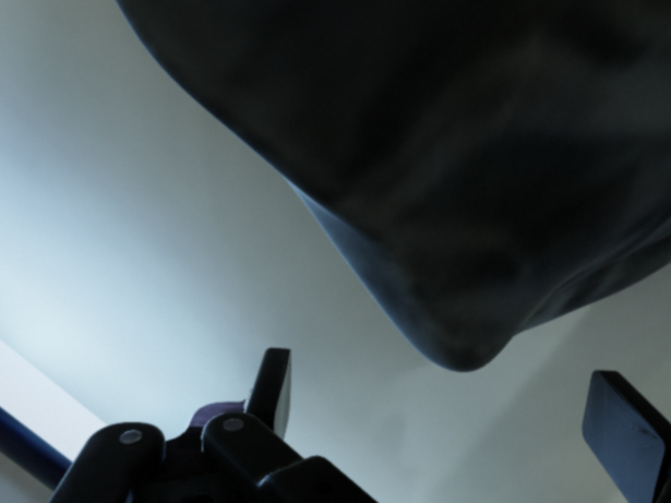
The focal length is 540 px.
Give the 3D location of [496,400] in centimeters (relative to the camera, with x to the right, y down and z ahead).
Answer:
(8.2, 7.6, 27.3)

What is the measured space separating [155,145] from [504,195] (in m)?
0.17

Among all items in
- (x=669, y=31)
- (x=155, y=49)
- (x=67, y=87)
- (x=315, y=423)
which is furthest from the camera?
(x=315, y=423)

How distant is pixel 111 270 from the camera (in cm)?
27.4

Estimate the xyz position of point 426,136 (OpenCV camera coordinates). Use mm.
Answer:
(21, -26, 122)

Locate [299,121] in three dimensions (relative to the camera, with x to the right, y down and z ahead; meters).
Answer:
(-0.009, -0.031, 0.130)

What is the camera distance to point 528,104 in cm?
11.4

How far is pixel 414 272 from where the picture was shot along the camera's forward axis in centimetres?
14.0

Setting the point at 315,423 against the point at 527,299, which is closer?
the point at 527,299

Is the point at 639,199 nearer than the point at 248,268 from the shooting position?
Yes

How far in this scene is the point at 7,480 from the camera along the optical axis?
0.839 ft

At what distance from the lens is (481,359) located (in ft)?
0.47

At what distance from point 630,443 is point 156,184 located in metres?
0.21

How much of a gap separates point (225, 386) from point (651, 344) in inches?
8.42

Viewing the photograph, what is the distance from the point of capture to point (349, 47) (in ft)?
0.39

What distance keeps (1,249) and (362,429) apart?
0.679ft

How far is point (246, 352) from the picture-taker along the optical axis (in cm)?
28.2

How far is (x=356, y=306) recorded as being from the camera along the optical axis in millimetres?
264

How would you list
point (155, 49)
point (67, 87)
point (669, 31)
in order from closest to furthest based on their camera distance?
point (669, 31) < point (155, 49) < point (67, 87)

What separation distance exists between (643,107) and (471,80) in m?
0.04

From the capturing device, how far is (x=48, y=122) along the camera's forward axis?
25.0 centimetres

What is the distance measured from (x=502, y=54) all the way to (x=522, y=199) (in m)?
0.03

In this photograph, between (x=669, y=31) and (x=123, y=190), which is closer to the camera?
(x=669, y=31)
